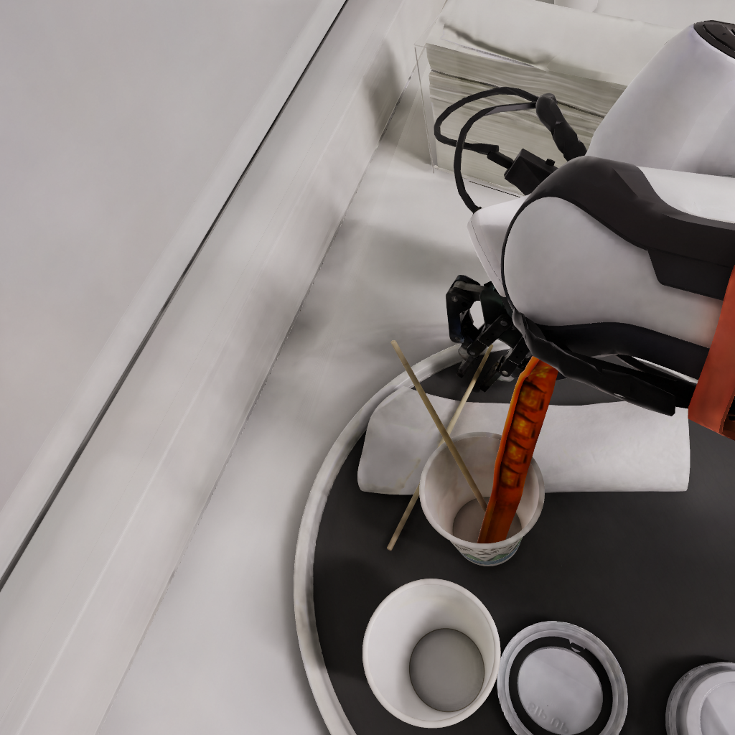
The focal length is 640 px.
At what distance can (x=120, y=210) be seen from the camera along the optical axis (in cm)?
57.5

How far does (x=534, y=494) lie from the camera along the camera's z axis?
1.567ft

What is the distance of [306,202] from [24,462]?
1.271ft

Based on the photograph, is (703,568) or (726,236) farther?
(703,568)

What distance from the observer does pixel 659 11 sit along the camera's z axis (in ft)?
2.948

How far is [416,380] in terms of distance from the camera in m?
0.451

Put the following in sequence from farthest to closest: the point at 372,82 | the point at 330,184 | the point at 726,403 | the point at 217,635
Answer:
the point at 372,82, the point at 330,184, the point at 217,635, the point at 726,403

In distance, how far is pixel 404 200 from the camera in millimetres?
810

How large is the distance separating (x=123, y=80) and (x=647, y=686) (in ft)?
2.100

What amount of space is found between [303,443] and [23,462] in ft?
0.837

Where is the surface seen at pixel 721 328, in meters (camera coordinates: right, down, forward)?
(0.128, -0.014, 0.233)

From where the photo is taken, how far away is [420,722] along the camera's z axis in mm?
394

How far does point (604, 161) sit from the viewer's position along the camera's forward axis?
0.972ft

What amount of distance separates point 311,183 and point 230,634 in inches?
18.62

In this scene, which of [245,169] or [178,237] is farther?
[245,169]

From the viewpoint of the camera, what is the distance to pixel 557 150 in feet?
2.276

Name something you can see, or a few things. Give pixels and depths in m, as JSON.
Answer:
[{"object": "paper cup", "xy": [444, 670], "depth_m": 0.500}, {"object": "white lid", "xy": [565, 705], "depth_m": 0.480}, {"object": "orange strip", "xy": [526, 407], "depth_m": 0.435}, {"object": "pale stick", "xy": [423, 397], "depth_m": 0.458}]

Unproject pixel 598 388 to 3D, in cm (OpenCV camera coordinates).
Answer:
(10.0, 0.9, 27.6)
